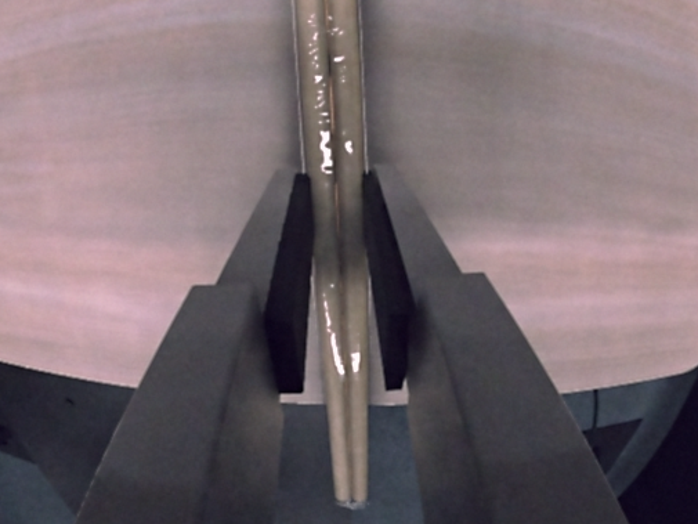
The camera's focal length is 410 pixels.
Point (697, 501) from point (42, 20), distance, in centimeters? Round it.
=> 137 centimeters
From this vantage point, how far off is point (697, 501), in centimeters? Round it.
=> 67 centimeters
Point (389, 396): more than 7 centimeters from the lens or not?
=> Yes
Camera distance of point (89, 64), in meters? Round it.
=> 0.08 meters
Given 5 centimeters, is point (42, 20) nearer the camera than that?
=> No
